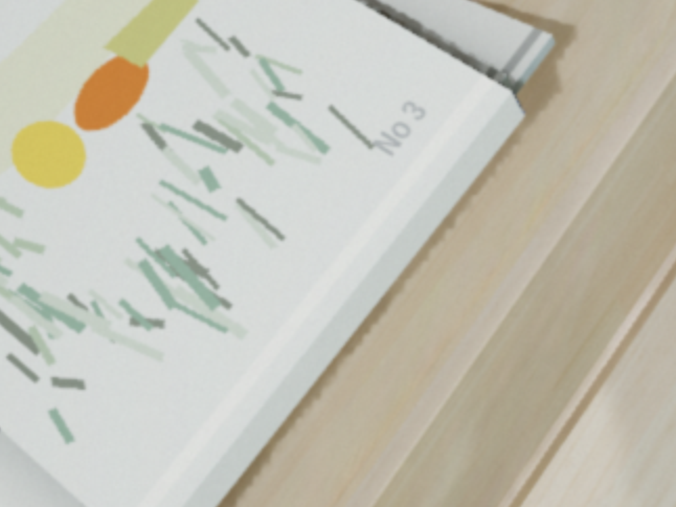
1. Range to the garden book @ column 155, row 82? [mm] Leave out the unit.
334
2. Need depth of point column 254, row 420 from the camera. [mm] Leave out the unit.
297
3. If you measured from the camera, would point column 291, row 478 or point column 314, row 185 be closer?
point column 314, row 185
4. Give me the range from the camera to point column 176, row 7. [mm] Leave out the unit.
339
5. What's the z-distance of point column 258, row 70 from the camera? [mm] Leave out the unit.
325
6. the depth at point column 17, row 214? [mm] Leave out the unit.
334
